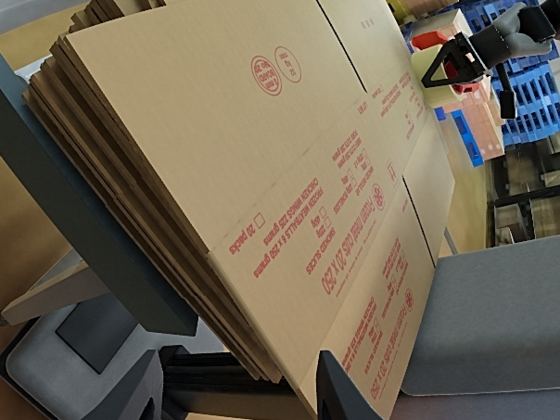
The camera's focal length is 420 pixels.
Camera distance of the spot at pixel (328,273)? Roughly is fine.
29 centimetres
What's the z-distance of the spot at pixel (182,404) from the camera? Roughly is fine.
86 centimetres
Checking: how far is the spot at pixel (503,378) from my camera right now? Roughly is fine.
36 centimetres
Compute the norm of the vector from the spot at pixel (183,270) to the spot at pixel (503,378). Roughly is fine.
34 centimetres
what is distance of the spot at pixel (0,91) to the camera
Roughly is fine.
29 centimetres
Along the viewing direction, how far away is the spot at pixel (209,22)? Roughly is fine.
25 centimetres
